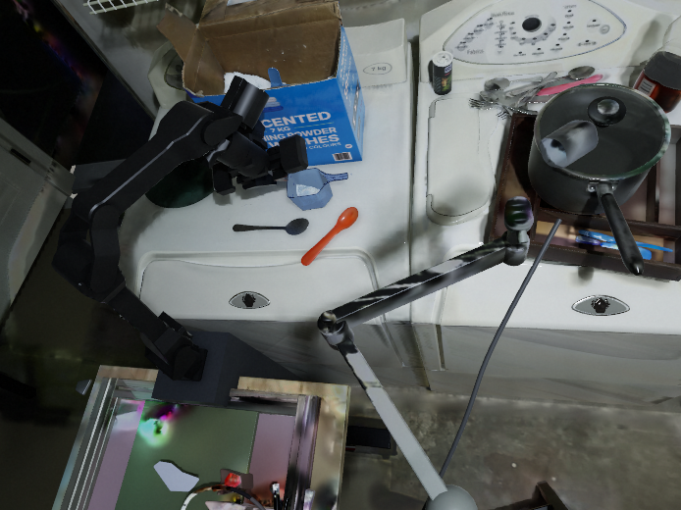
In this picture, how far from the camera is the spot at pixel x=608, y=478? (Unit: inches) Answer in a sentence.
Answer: The camera is 54.9 inches from the spot at pixel x=608, y=478.
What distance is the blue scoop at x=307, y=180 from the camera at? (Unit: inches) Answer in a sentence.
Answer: It's about 38.3 inches away.
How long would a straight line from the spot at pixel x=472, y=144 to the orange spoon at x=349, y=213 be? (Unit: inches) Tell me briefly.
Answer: About 11.7 inches.
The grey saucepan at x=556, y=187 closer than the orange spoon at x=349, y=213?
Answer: yes
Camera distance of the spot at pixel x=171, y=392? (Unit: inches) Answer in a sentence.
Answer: Its depth is about 35.9 inches.
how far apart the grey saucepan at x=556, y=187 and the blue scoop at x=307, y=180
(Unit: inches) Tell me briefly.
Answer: 19.3 inches or so.
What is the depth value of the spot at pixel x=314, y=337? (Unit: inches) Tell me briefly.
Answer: Roughly 42.6 inches from the viewpoint.
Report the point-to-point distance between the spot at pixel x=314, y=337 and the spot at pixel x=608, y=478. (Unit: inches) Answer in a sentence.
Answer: I'd say 41.8 inches.
